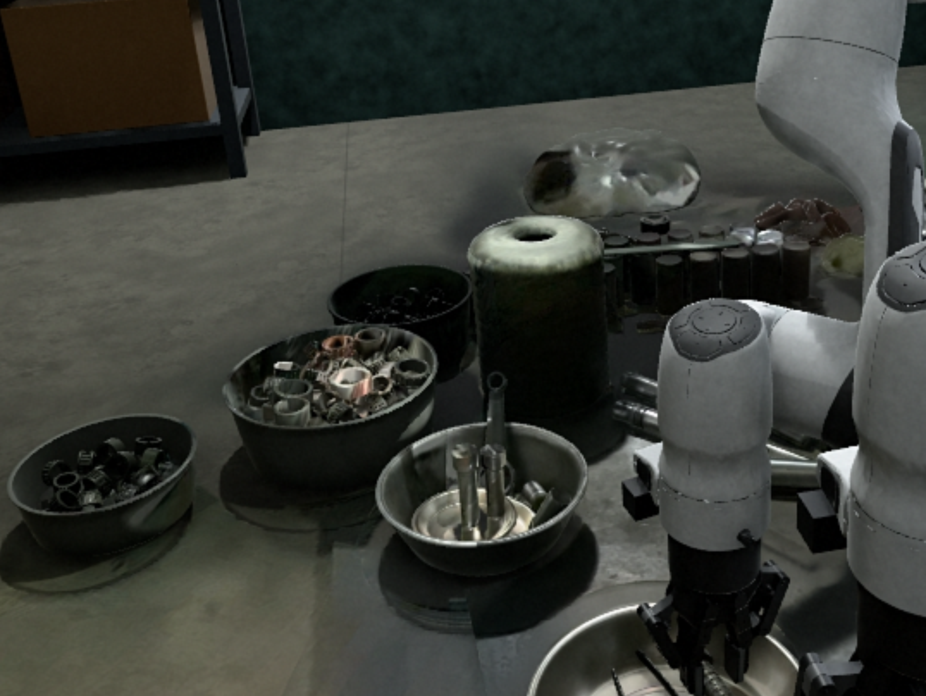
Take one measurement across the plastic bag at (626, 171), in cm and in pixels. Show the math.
Actual span ≈ 33.5 cm
Endpoints: (524, 176), (698, 168)
Span in the image = √((698 - 524)² + (176 - 168)²) = 174 px
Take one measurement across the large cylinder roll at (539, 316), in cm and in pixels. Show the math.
Actual span ≈ 26.3 cm
Endpoints: (534, 215), (544, 418)
Span in the image = √((544 - 534)² + (418 - 215)²) = 203 px
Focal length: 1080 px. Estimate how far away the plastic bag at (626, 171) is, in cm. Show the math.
Depth = focal length · actual span / span in the image = 1080 · 33.5 / 174 = 207.9 cm
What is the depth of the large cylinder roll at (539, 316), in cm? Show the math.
Depth = focal length · actual span / span in the image = 1080 · 26.3 / 203 = 139.9 cm
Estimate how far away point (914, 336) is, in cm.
49.6
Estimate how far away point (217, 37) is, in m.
2.300
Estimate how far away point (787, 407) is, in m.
0.840
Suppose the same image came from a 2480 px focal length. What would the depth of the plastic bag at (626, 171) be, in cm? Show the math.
Depth = focal length · actual span / span in the image = 2480 · 33.5 / 174 = 477.5 cm
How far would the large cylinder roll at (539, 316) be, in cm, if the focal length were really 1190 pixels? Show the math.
Depth = focal length · actual span / span in the image = 1190 · 26.3 / 203 = 154.2 cm
